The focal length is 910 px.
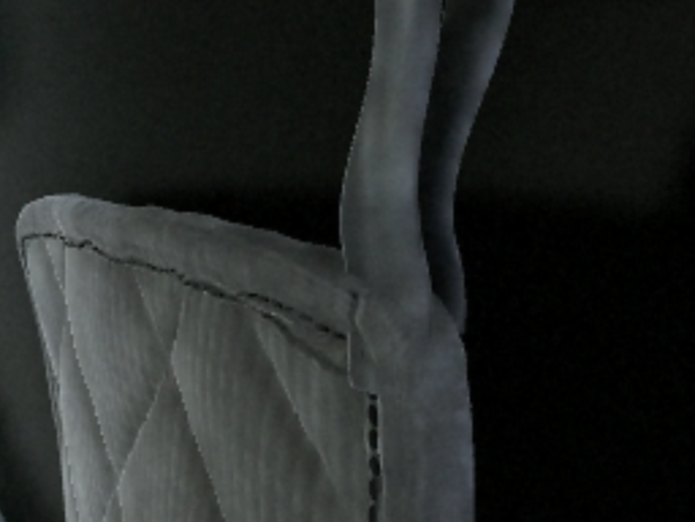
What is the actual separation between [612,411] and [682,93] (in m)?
0.04

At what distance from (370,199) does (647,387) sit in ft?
0.17

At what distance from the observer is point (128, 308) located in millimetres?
167

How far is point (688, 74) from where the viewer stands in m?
0.12

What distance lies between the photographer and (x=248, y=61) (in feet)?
0.62

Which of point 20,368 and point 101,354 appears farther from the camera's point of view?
point 20,368

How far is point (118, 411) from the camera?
183 mm

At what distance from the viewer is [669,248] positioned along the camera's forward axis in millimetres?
123

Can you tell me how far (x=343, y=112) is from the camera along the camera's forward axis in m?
0.17

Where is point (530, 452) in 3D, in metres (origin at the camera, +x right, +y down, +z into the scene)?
(0.029, 0.030, 0.143)

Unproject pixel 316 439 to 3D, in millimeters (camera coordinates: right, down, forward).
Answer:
(-4, 23, 113)

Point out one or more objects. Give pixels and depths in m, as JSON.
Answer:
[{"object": "grey quilted mat", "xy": [229, 433], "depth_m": 0.132}]

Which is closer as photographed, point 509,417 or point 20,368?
point 509,417

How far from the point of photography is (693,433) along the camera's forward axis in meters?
0.12

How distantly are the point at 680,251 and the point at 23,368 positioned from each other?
0.24m

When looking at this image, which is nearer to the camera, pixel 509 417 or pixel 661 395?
pixel 661 395

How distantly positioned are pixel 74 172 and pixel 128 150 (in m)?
0.03

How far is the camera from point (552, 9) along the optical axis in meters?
0.13
